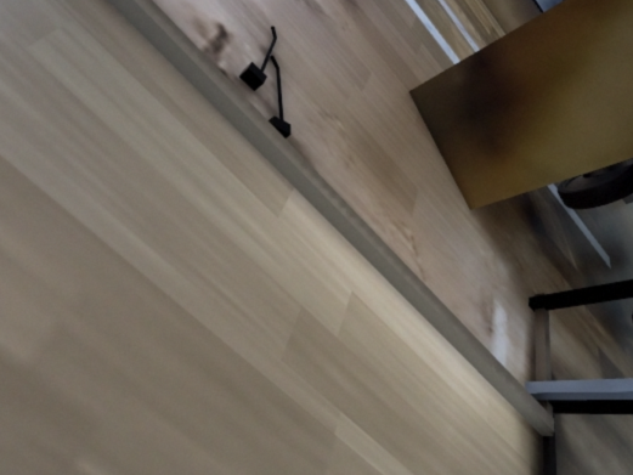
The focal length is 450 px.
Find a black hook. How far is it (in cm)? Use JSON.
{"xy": [280, 125], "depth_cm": 53.3}
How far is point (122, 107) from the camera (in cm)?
43.0
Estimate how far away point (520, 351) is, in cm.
74.2
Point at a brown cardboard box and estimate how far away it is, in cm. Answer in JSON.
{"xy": [530, 80], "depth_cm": 69.5}
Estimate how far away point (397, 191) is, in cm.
68.3
